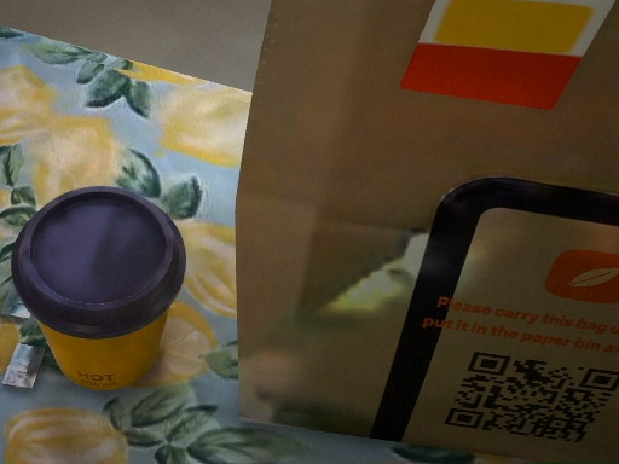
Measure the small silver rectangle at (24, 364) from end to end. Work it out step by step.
Physical size ≈ 2.8 cm
Opposite edges: (17, 387), (31, 345)
Size in pixels = √((31 - 17)² + (387 - 345)²) = 44 px
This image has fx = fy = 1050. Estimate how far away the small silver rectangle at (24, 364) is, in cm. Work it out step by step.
Depth = focal length · physical size / size in pixels = 1050 · 2.8 / 44 = 66.8 cm
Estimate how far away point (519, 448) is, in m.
0.65
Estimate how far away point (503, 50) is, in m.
0.40
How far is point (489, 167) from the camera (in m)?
0.46
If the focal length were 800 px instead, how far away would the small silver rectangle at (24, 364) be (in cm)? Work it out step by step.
Depth = focal length · physical size / size in pixels = 800 · 2.8 / 44 = 50.9 cm
